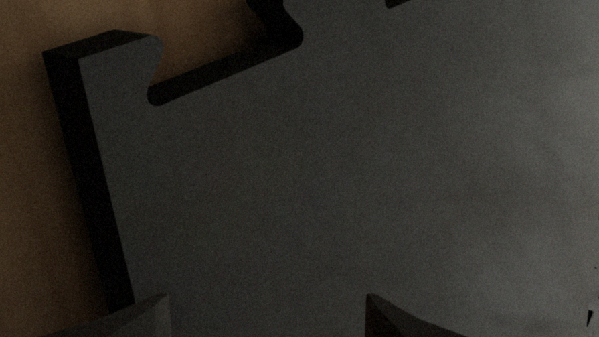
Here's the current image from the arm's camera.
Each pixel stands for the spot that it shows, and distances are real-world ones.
<question>Give an estimate of the distance between the spot at x=264, y=88 and the spot at x=6, y=27.</question>
<answer>3.1 inches.</answer>
<question>Can you tell me which is farther away, the spot at x=6, y=27 or the spot at x=425, y=84?</question>
<answer>The spot at x=425, y=84.</answer>
<question>Measure how far the spot at x=345, y=257 and the spot at x=479, y=216 are from each other.</question>
<answer>5.2 inches.</answer>
<question>Tell me how far it is between the spot at x=263, y=94 and the spot at x=107, y=44.</question>
<answer>2.3 inches.</answer>
<question>Guess how far the spot at x=345, y=257 is from the lens.</question>
<answer>11.2 inches.</answer>
<question>Depth ordering question: the spot at x=479, y=216 in front of the spot at x=263, y=94 relative to the camera?</question>
<answer>No.</answer>
